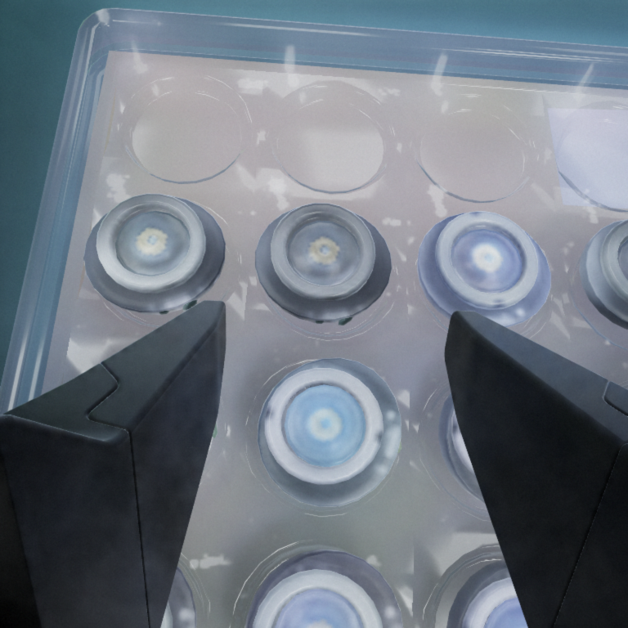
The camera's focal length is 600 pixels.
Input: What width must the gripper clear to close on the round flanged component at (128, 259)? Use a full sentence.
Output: For the round flanged component at (128, 259), the width is 3.9 cm.
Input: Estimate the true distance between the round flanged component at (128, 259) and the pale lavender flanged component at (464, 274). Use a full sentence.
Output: The round flanged component at (128, 259) and the pale lavender flanged component at (464, 274) are 9.5 cm apart.
